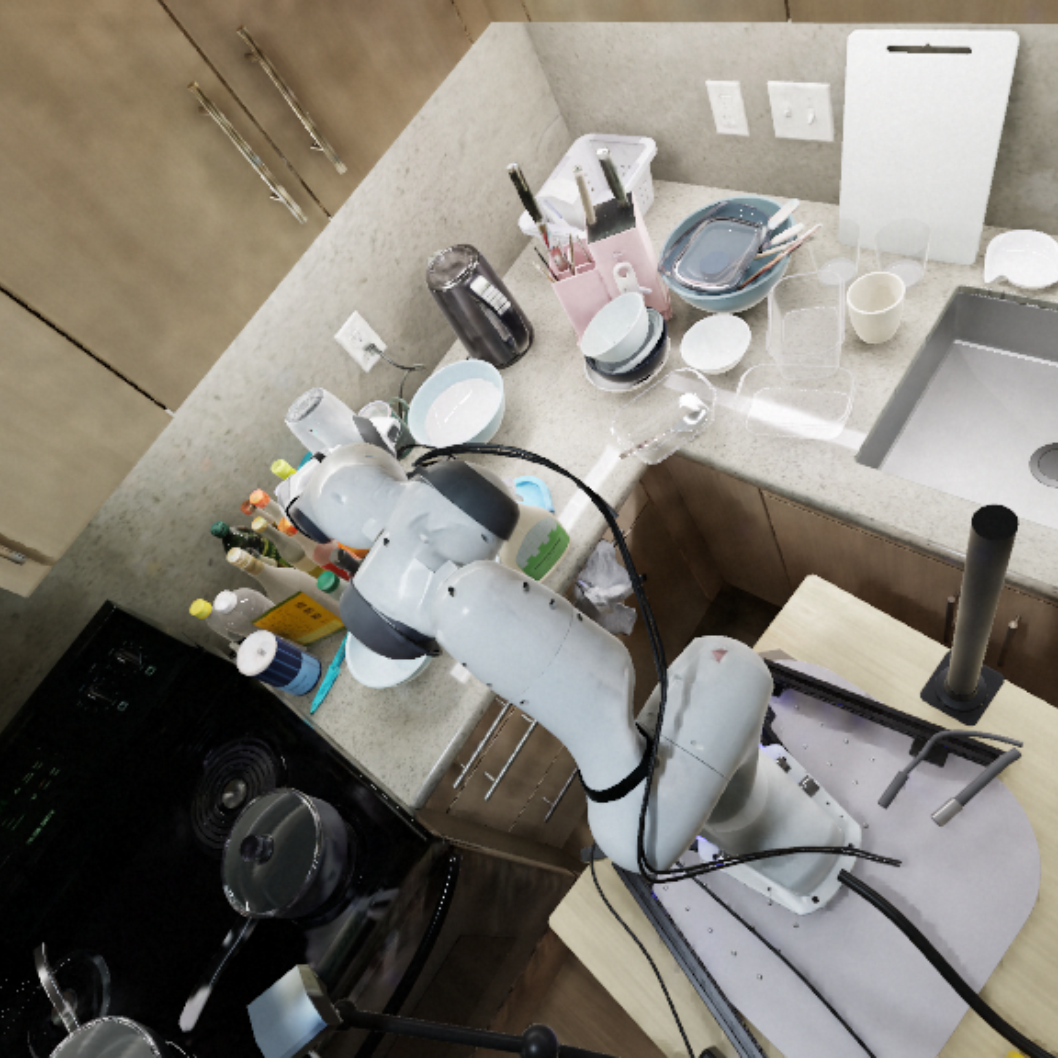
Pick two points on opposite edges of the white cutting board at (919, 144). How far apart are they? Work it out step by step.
True span ≈ 24.6 cm
Edges: (843, 141), (997, 149)
Span in pixels = sqrt((997 - 843)^2 + (149 - 141)^2) = 154 px
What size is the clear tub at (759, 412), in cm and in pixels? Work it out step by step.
True span ≈ 19.9 cm
Edges: (734, 395), (852, 404)
Span in pixels = sqrt((852 - 734)^2 + (404 - 395)^2) = 118 px
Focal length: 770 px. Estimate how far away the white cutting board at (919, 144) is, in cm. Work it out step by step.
Distance from the camera = focal length * true span / span in pixels = 770 * 24.6 / 154 = 123.0 cm
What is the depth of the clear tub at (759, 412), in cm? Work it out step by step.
Distance from the camera = focal length * true span / span in pixels = 770 * 19.9 / 118 = 129.9 cm
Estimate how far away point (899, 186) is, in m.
1.337
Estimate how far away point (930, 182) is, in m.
1.299
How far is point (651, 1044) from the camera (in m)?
1.749
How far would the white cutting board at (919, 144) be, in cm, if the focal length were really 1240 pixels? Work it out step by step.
Distance from the camera = focal length * true span / span in pixels = 1240 * 24.6 / 154 = 198.1 cm
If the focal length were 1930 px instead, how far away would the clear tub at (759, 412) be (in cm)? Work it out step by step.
Distance from the camera = focal length * true span / span in pixels = 1930 * 19.9 / 118 = 325.5 cm
